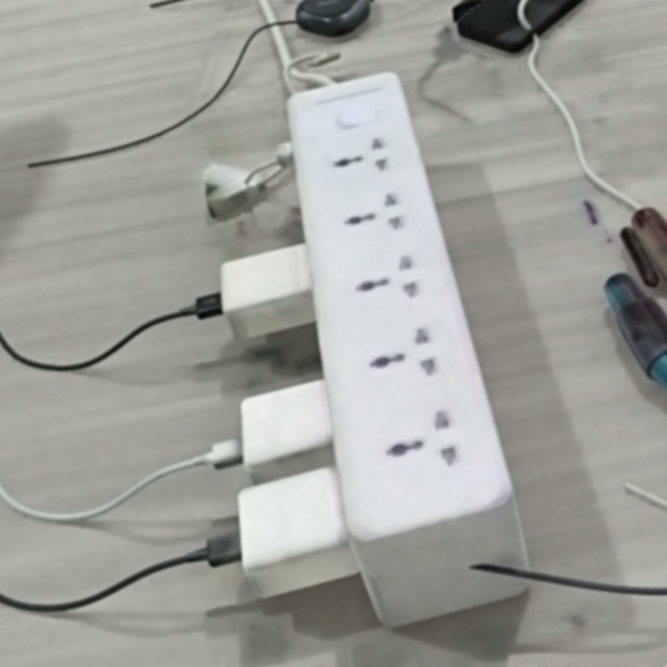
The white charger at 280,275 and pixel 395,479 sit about 175 mm from each other.
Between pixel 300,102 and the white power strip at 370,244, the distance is 144 mm.
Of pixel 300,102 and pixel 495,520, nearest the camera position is pixel 495,520.
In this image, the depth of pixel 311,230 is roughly 625 mm.
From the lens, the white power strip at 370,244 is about 607 mm away.
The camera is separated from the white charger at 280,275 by 640 mm.
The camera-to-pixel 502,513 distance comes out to 487 mm.
